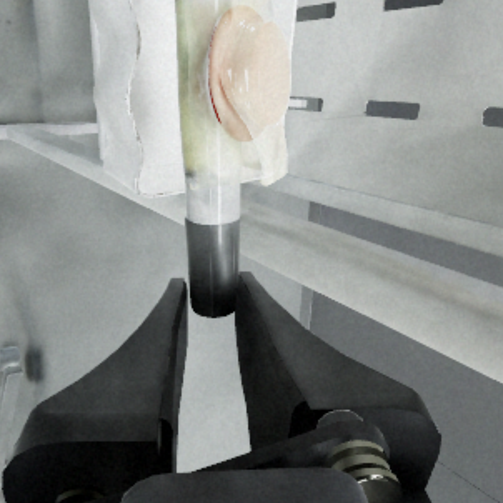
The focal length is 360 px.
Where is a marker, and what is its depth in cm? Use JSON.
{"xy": [222, 34], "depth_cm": 7.0}
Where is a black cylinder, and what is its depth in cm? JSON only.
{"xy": [219, 290], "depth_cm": 10.3}
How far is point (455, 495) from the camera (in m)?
1.231
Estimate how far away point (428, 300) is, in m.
0.130
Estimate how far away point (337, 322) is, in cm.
142.3
